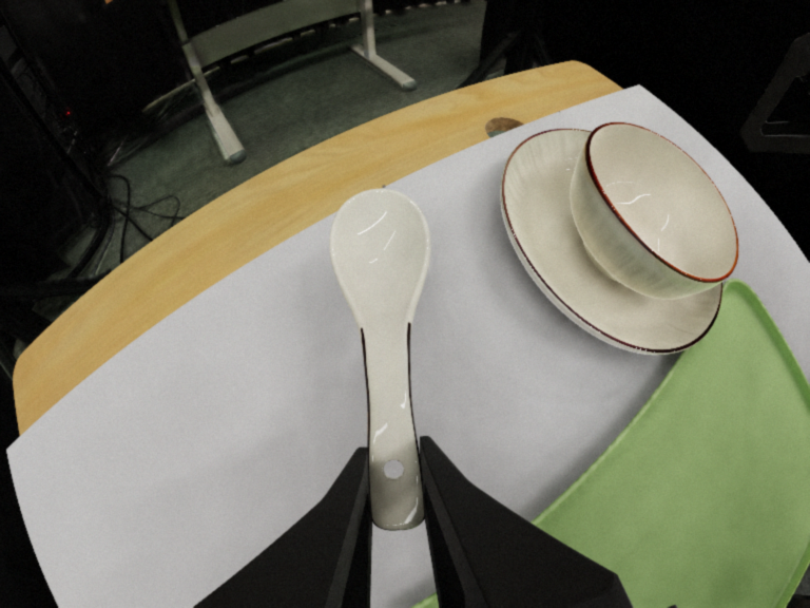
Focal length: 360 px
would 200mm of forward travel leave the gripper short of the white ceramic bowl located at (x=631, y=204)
no
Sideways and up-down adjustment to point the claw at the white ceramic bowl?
right by 174mm, up by 75mm
